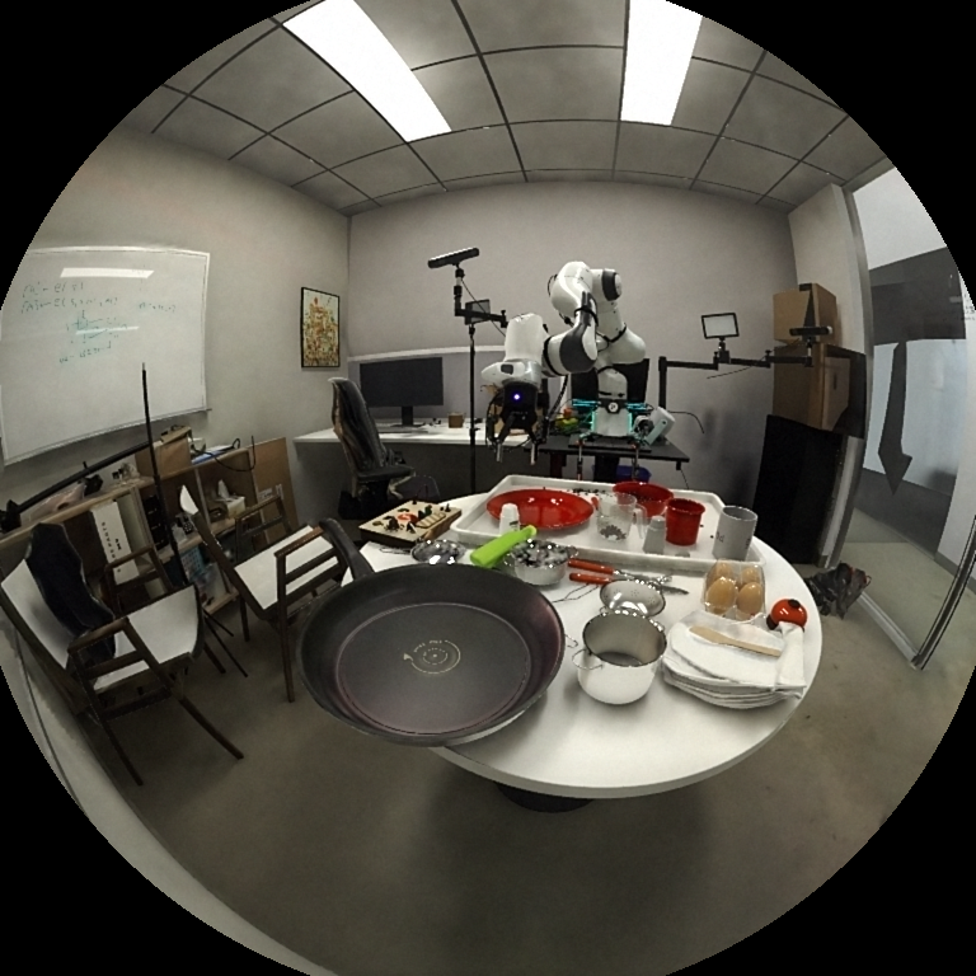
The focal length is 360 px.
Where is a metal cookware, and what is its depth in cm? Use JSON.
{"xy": [525, 552], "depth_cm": 59.8}
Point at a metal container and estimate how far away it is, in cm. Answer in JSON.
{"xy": [610, 656], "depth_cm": 39.9}
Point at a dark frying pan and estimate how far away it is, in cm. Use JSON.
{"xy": [503, 646], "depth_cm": 42.4}
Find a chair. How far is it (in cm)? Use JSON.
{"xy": [155, 655], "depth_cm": 64.4}
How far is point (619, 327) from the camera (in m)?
1.115
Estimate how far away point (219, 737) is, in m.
0.671
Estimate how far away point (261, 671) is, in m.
1.131
